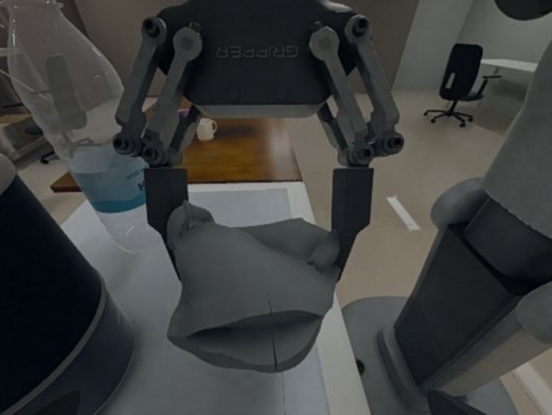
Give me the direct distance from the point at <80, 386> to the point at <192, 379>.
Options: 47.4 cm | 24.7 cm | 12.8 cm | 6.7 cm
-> 6.7 cm
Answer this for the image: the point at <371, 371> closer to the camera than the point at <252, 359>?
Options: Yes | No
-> No
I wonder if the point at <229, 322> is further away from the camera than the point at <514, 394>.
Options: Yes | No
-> No
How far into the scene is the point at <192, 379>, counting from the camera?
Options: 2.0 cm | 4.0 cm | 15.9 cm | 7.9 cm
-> 15.9 cm
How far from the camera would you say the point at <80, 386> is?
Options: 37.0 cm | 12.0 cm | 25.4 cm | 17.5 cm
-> 12.0 cm
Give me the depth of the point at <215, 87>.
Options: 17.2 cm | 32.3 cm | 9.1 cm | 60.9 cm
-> 9.1 cm
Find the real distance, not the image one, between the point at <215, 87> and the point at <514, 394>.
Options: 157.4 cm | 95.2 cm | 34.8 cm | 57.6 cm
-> 157.4 cm
